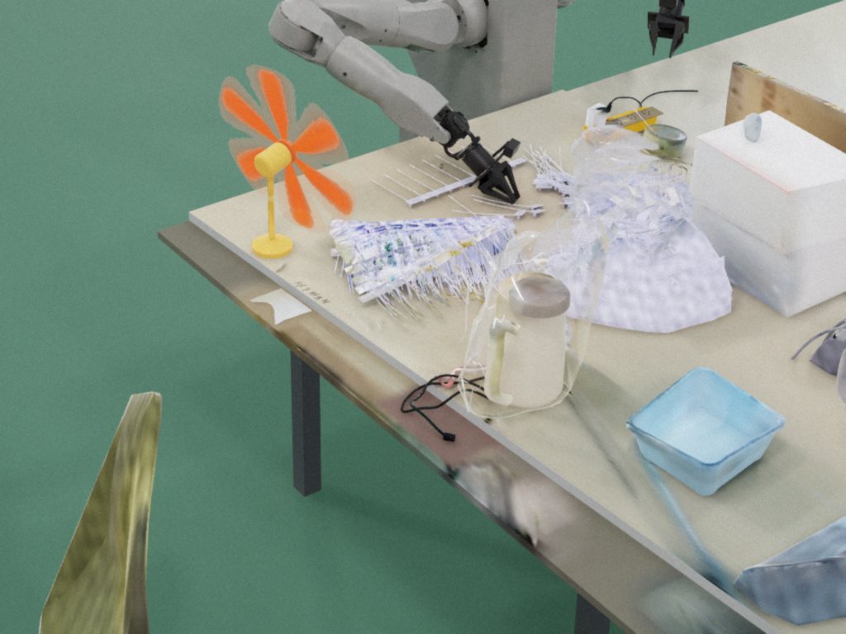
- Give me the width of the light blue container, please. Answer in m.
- 0.22 m, roughly.
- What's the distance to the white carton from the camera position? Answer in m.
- It's 4.02 m away.
